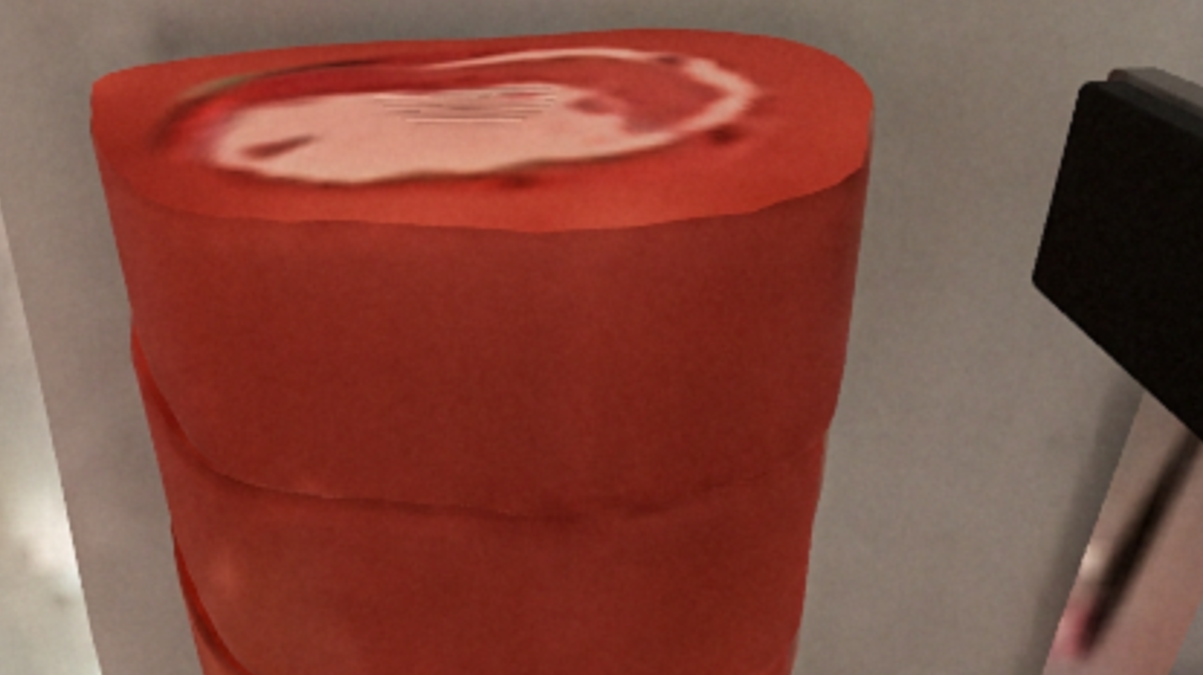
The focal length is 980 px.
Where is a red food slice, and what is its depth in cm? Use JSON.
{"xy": [534, 233], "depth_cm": 8.1}
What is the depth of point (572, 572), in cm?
9.8
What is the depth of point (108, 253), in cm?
15.7
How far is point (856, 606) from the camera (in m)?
0.200
